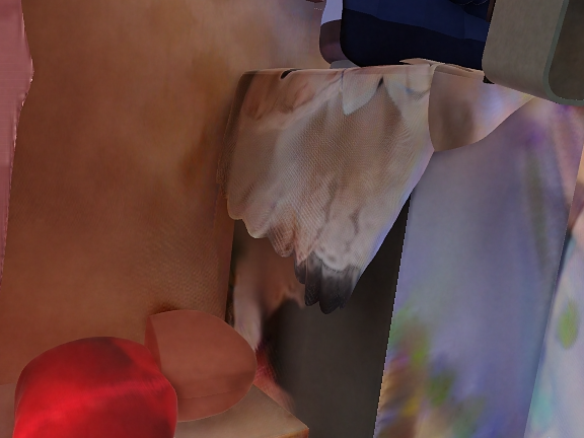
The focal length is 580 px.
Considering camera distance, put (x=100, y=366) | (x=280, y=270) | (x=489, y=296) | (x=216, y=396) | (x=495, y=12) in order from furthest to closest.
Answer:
(x=280, y=270) → (x=489, y=296) → (x=216, y=396) → (x=100, y=366) → (x=495, y=12)

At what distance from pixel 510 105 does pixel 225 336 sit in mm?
352

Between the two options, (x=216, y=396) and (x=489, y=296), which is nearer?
(x=216, y=396)

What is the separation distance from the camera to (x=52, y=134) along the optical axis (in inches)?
22.80

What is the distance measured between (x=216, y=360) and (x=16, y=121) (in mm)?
276

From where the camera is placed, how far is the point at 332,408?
0.564 meters

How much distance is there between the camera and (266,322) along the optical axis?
65.3cm

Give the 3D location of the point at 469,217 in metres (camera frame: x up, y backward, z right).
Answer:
(0.001, -0.537, 0.161)

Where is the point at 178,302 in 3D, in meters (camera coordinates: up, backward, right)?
(-0.104, -0.710, -0.140)

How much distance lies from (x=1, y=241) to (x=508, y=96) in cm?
44.9

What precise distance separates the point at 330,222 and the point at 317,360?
0.524 feet

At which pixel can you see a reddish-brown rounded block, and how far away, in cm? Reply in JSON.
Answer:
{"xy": [209, 349], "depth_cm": 55.9}

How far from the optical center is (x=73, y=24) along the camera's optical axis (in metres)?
0.570

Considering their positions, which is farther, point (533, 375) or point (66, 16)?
point (533, 375)

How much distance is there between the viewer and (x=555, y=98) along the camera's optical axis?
1.229 ft

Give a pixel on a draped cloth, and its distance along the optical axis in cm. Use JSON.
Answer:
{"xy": [313, 165], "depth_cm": 53.5}

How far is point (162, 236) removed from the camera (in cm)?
67.8

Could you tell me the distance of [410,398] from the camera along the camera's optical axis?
0.541m

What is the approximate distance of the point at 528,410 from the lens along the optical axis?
2.222 feet
